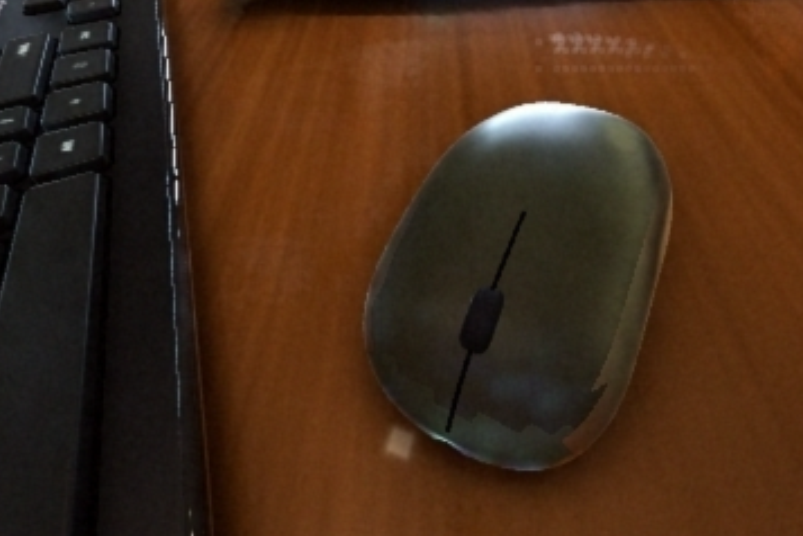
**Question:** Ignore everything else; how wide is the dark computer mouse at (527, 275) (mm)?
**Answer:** roughly 48 mm

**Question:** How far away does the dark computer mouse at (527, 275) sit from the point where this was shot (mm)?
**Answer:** roughly 74 mm

